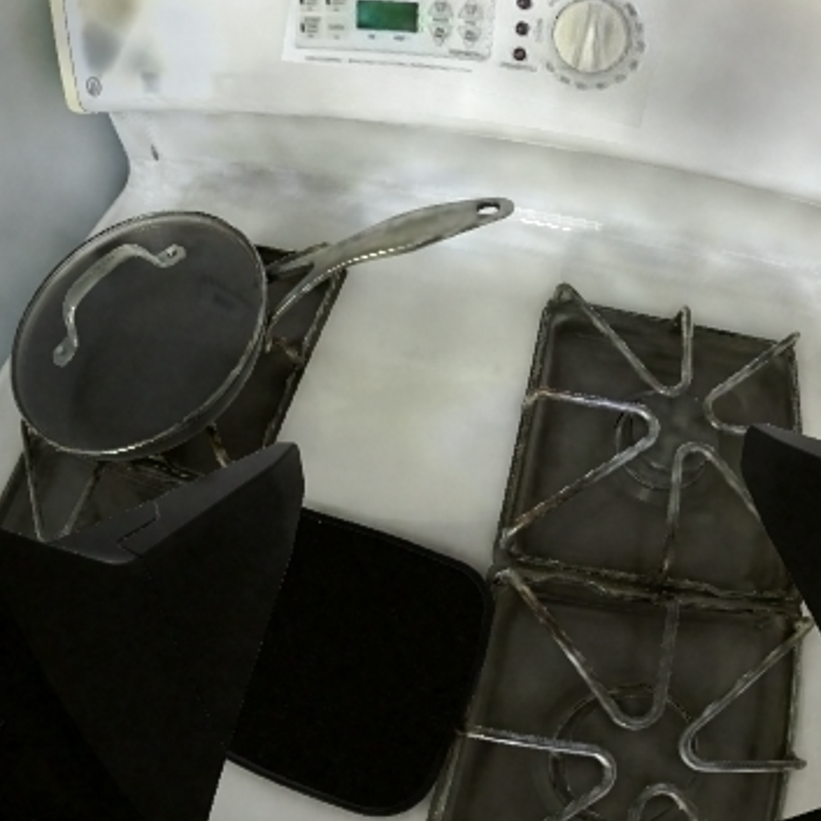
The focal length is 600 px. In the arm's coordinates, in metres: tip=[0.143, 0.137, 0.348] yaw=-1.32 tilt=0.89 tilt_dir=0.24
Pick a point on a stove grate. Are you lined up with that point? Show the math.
Stove grate: pixel (554, 301)
Spot straight below the gripper: (488, 627)
Error right in the picture: about 0.064 m
Error up in the picture: about 0.249 m
Picture right, in the arm's axes = (cos(yaw), sin(yaw)) = (cos(-1.32), sin(-1.32)) = (0.248, -0.969)
Picture up, in the arm's axes = (-sin(yaw), cos(yaw)) = (0.969, 0.248)
Move = error right * picture right + error up * picture up = 0.064 * (0.248, -0.969) + 0.249 * (0.969, 0.248) = (0.257, 0.000) m
Goal = tip + move = (0.143, 0.137) + (0.257, 0.000) = (0.400, 0.137) m
Length of the move = sqrt(0.257^2 + 0.000^2) = 0.257 m
Lined up (within 0.02 m)? 0.257 >= 0.02, so no
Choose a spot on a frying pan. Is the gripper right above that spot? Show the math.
Frying pan: pixel (431, 219)
Spot straight below the gripper: (488, 627)
Error right in the picture: about -0.030 m
Error up in the picture: about 0.234 m
Picture right, in the arm's axes = (cos(yaw), sin(yaw)) = (cos(-1.32), sin(-1.32)) = (0.248, -0.969)
Picture up, in the arm's axes = (-sin(yaw), cos(yaw)) = (0.969, 0.248)
Move = error right * picture right + error up * picture up = -0.030 * (0.248, -0.969) + 0.234 * (0.969, 0.248) = (0.219, 0.087) m
Goal = tip + move = (0.143, 0.137) + (0.219, 0.087) = (0.362, 0.224) m
Length of the move = sqrt(0.219^2 + 0.087^2) = 0.236 m
Lined up (within 0.02 m)? 0.236 >= 0.02, so no
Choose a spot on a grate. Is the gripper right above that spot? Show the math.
Grate: pixel (689, 757)
Spot straight below the gripper: (488, 627)
Error right in the picture: about 0.108 m
Error up in the picture: about -0.092 m
Picture right, in the arm's axes = (cos(yaw), sin(yaw)) = (cos(-1.32), sin(-1.32)) = (0.248, -0.969)
Picture up, in the arm's axes = (-sin(yaw), cos(yaw)) = (0.969, 0.248)
Move = error right * picture right + error up * picture up = 0.108 * (0.248, -0.969) + (-0.092) * (0.969, 0.248) = (-0.062, -0.127) m
Goal = tip + move = (0.143, 0.137) + (-0.062, -0.127) = (0.081, 0.010) m
Length of the move = sqrt((-0.062)^2 + (-0.127)^2) = 0.141 m
Lined up (within 0.02 m)? 0.141 >= 0.02, so no
